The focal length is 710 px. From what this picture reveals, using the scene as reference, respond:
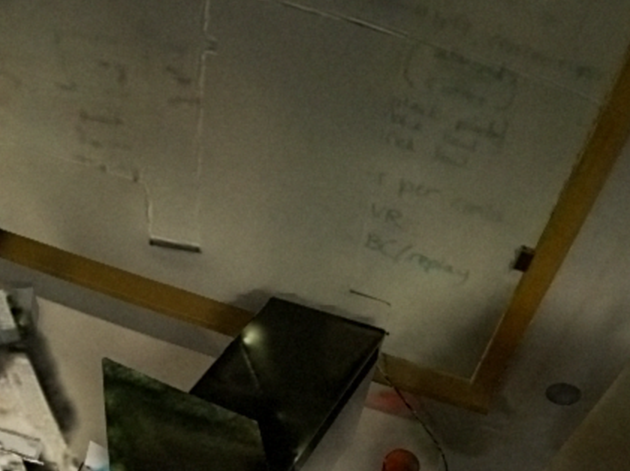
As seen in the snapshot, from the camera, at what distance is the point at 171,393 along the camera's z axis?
971 mm

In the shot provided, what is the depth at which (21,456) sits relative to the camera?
1.431 metres

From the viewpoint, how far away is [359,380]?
4.089 feet

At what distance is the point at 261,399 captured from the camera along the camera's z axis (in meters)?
1.170

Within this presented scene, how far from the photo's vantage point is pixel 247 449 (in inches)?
36.36

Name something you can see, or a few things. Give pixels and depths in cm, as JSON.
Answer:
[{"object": "black computer equipment", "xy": [304, 417], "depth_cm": 115.5}, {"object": "black flat slab", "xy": [177, 443], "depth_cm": 91.9}]

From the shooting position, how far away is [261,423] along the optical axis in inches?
44.81

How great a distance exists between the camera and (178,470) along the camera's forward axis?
89.2cm
